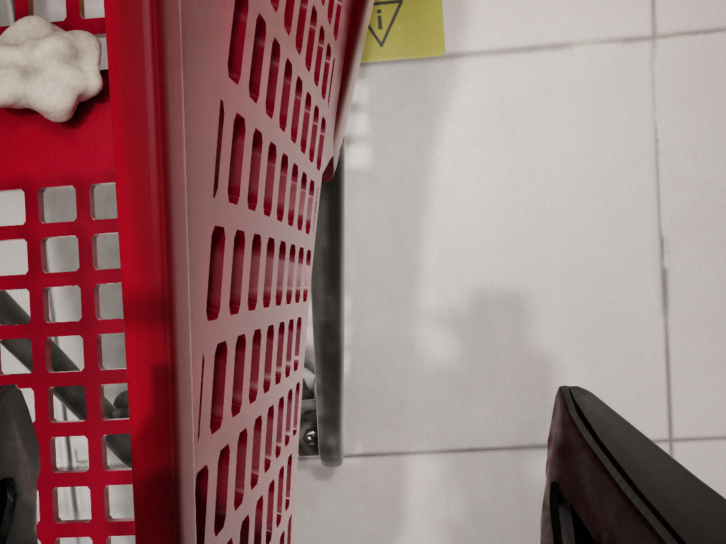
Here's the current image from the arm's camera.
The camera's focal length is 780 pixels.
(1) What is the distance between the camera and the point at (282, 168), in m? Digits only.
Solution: 0.28
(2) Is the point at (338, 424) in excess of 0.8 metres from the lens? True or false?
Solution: false
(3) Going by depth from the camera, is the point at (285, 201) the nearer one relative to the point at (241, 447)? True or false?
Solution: false
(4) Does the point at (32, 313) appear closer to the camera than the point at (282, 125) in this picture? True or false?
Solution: false
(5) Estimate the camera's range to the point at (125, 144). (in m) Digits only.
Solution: 0.14
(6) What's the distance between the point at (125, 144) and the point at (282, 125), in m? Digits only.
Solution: 0.13
